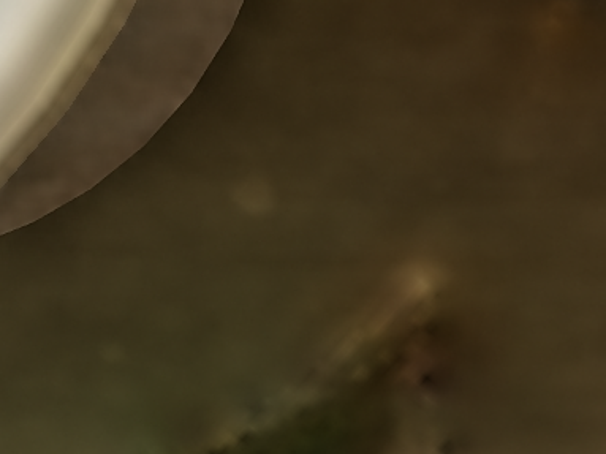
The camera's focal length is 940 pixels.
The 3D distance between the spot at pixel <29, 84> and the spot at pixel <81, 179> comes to 4 cm.
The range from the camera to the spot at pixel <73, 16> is 7 cm.
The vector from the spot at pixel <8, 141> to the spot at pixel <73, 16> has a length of 1 cm.
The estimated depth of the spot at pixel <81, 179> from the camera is 11 cm.
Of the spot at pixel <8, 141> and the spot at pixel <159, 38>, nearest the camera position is the spot at pixel <8, 141>.
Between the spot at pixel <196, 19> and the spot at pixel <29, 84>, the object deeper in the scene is the spot at pixel <196, 19>.
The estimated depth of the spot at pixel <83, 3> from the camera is 7 cm.
